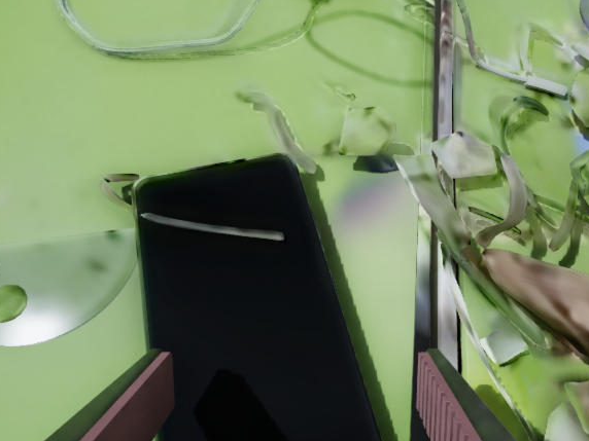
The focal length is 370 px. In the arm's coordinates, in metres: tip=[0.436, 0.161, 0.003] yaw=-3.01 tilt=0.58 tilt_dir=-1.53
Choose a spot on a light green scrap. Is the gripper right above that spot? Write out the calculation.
Light green scrap: pixel (374, 121)
Spot straight below the gripper: (298, 362)
Error right in the picture ≈ 0.036 m
Error up in the picture ≈ 0.117 m
Picture right, in the arm's axes = (cos(yaw), sin(yaw)) = (cos(-3.01), sin(-3.01)) = (-0.991, -0.131)
Picture up, in the arm's axes = (-sin(yaw), cos(yaw)) = (0.131, -0.991)
Move = error right × picture right + error up × picture up = 0.036 × (-0.991, -0.131) + 0.117 × (0.131, -0.991) = (-0.020, -0.121) m
New position = tip + move = (0.436, 0.161) + (-0.020, -0.121) = (0.416, 0.040) m
Distance to move = √((-0.020)² + (-0.121)²) = 0.123 m
Lined up (within 0.02 m)? 0.123 ≥ 0.02, so no
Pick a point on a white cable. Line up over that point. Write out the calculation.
White cable: pixel (253, 4)
Spot straight below the gripper: (298, 362)
Error right in the picture ≈ -0.033 m
Error up in the picture ≈ 0.204 m
Picture right, in the arm's axes = (cos(yaw), sin(yaw)) = (cos(-3.01), sin(-3.01)) = (-0.991, -0.131)
Picture up, in the arm's axes = (-sin(yaw), cos(yaw)) = (0.131, -0.991)
Move = error right × picture right + error up × picture up = -0.033 × (-0.991, -0.131) + 0.204 × (0.131, -0.991) = (0.059, -0.198) m
New position = tip + move = (0.436, 0.161) + (0.059, -0.198) = (0.495, -0.037) m
Distance to move = √(0.059² + (-0.198)²) = 0.207 m
Lined up before the move (within 0.02 m)? 0.207 ≥ 0.02, so no
